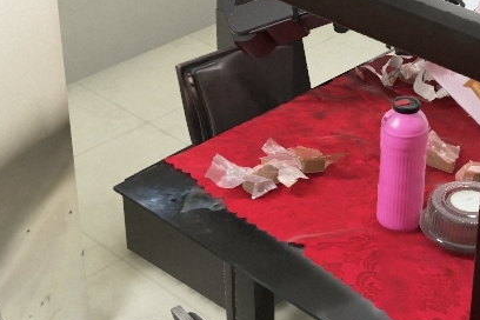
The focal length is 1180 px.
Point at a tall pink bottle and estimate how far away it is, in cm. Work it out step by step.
Position in the image: (407, 132)
Endpoints: (380, 168), (424, 172)
Apparent span = √((424 − 380)² + (172 − 168)²) = 44 px
Real span ≈ 9.5 cm
Depth = focal length × real span ÷ apparent span = 1180 × 9.5 ÷ 44 = 254.8 cm
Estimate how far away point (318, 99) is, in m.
3.099
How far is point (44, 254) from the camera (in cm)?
313.3
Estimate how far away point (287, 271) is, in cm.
248.3
